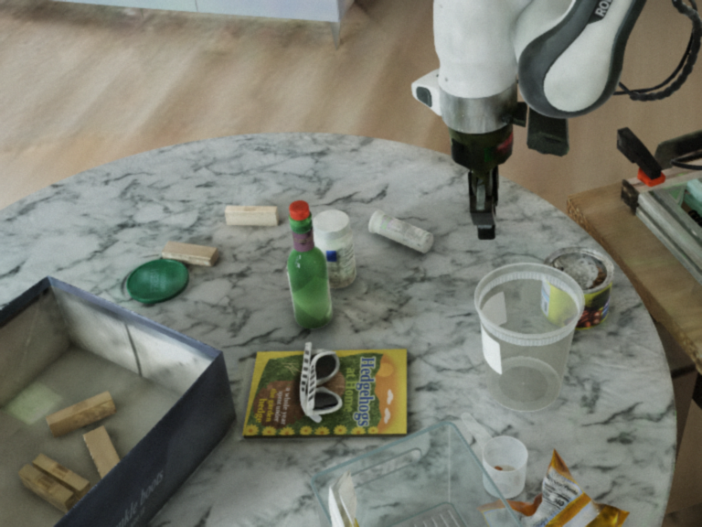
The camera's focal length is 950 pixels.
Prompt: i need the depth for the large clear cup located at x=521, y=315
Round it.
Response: About 110 centimetres

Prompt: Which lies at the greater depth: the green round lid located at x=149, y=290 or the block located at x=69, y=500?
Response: The green round lid

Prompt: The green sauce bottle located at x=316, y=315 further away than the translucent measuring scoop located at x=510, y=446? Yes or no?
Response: Yes

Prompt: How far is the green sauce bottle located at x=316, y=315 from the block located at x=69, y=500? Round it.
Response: About 36 centimetres

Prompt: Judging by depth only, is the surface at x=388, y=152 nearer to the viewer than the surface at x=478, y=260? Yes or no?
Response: No

